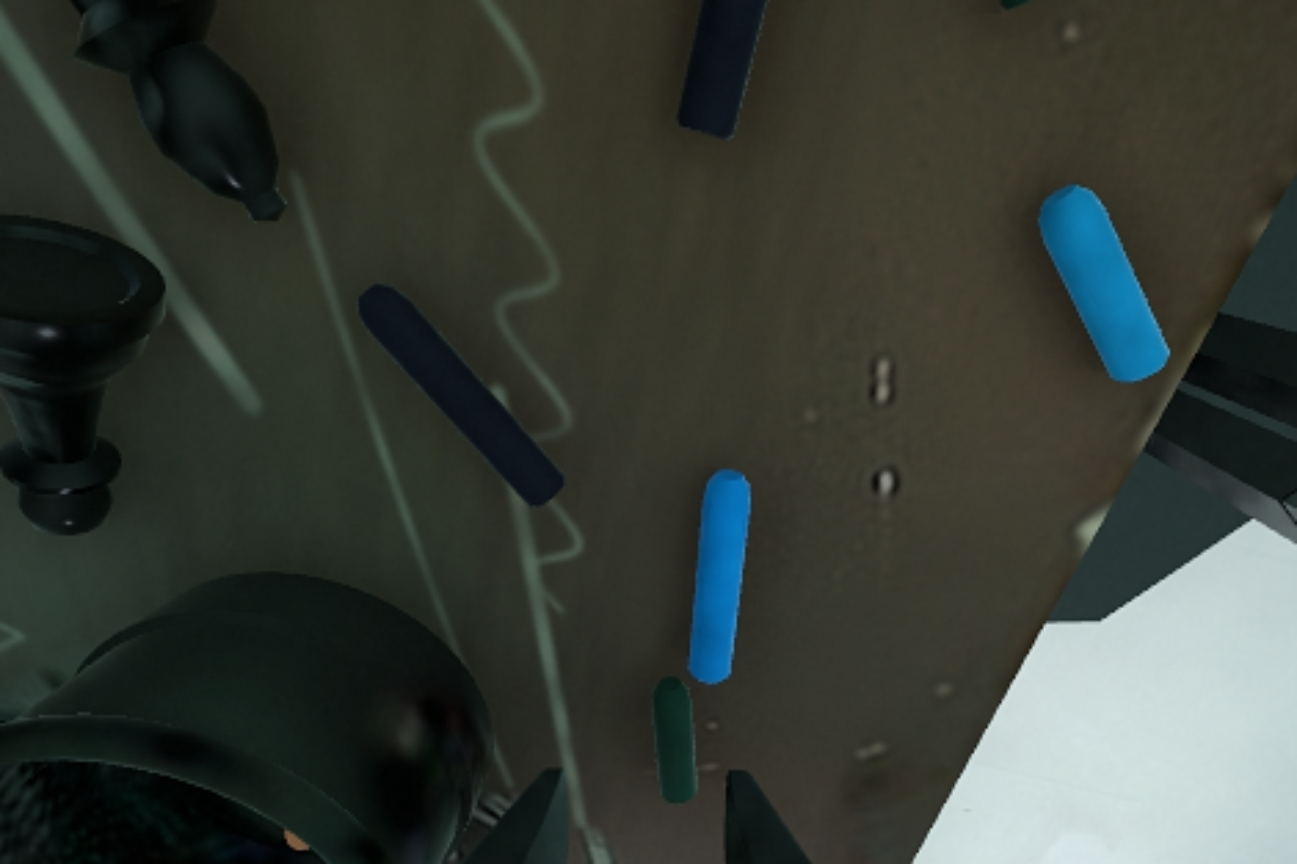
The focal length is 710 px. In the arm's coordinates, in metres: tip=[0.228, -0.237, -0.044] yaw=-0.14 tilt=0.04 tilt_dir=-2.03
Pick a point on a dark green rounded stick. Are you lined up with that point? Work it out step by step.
Dark green rounded stick: at (680, 785)
Going straight down, the gripper lands at: (651, 718)
Error right in the picture ≈ 0.005 m
Error up in the picture ≈ -0.008 m
Picture right, in the arm's axes = (cos(yaw), sin(yaw)) = (cos(-0.14), sin(-0.14)) = (0.990, -0.140)
Picture up, in the arm's axes = (-sin(yaw), cos(yaw)) = (0.140, 0.990)
Move = error right × picture right + error up × picture up = 0.005 × (0.990, -0.140) + (-0.008) × (0.140, 0.990) = (0.004, -0.009) m
Target = tip + move = (0.228, -0.237) + (0.004, -0.009) = (0.232, -0.246) m
Distance to move = √(0.004² + (-0.009)²) = 0.010 m
Lined up (within 0.02 m)? 0.010 < 0.02, so yes
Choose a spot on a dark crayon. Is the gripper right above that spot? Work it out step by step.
Dark crayon: at (470, 401)
Going straight down, the gripper lands at: (651, 718)
Error right in the picture ≈ -0.022 m
Error up in the picture ≈ 0.057 m
Picture right, in the arm's axes = (cos(yaw), sin(yaw)) = (cos(-0.14), sin(-0.14)) = (0.990, -0.140)
Picture up, in the arm's axes = (-sin(yaw), cos(yaw)) = (0.140, 0.990)
Move = error right × picture right + error up × picture up = -0.022 × (0.990, -0.140) + 0.057 × (0.140, 0.990) = (-0.014, 0.060) m
Target = tip + move = (0.228, -0.237) + (-0.014, 0.060) = (0.214, -0.177) m
Distance to move = √((-0.014)² + 0.060²) = 0.062 m
Lined up (within 0.02 m)? 0.062 ≥ 0.02, so no
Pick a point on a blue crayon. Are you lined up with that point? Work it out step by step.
Blue crayon: at (1083, 224)
Going straight down, the gripper lands at: (651, 718)
Error right in the picture ≈ 0.050 m
Error up in the picture ≈ 0.079 m
Picture right, in the arm's axes = (cos(yaw), sin(yaw)) = (cos(-0.14), sin(-0.14)) = (0.990, -0.140)
Picture up, in the arm's axes = (-sin(yaw), cos(yaw)) = (0.140, 0.990)
Move = error right × picture right + error up × picture up = 0.050 × (0.990, -0.140) + 0.079 × (0.140, 0.990) = (0.061, 0.071) m
Target = tip + move = (0.228, -0.237) + (0.061, 0.071) = (0.289, -0.166) m
Distance to move = √(0.061² + 0.071²) = 0.094 m
Lined up (within 0.02 m)? 0.094 ≥ 0.02, so no
